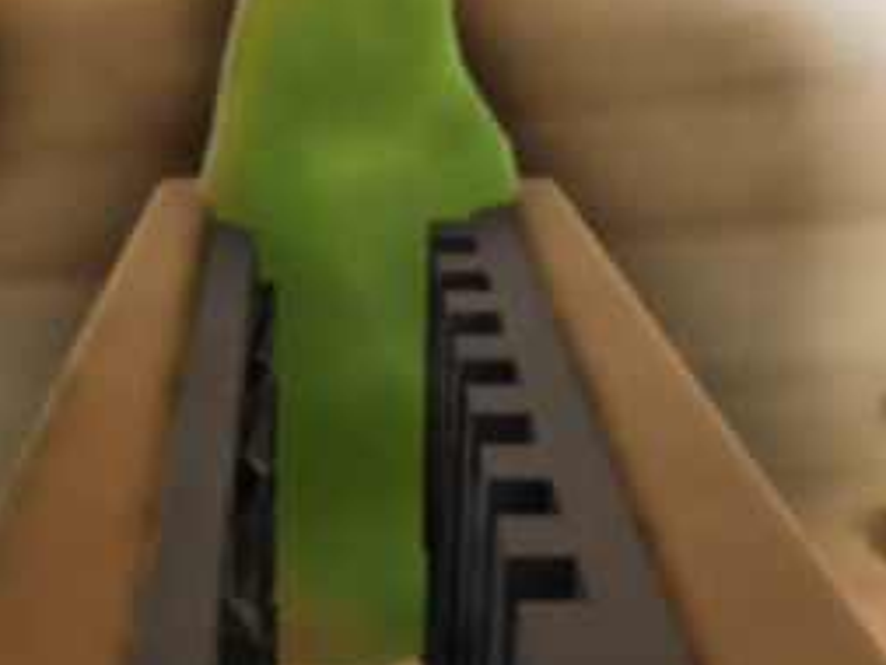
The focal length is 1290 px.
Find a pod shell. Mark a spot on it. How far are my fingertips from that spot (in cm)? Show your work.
Where the fingertips would meet: pixel (354, 382), depth ≈ 7.1 cm
Pod shell: pixel (302, 82), depth ≈ 6.1 cm
Ahead = object depth − fingertip depth = 6.1 − 7.1 = -1.0 cm
Right of the fingertips ≈ -0.3 cm
Down from the fingertips ≈ -1.6 cm
Straight-line distance = √(ahead² + right² + down²) = √((-1.0)² + (-0.3)² + (-1.6)²) = 1.9 cm
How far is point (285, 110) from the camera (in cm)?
6.1
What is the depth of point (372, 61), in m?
0.061
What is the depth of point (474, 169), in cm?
6.3
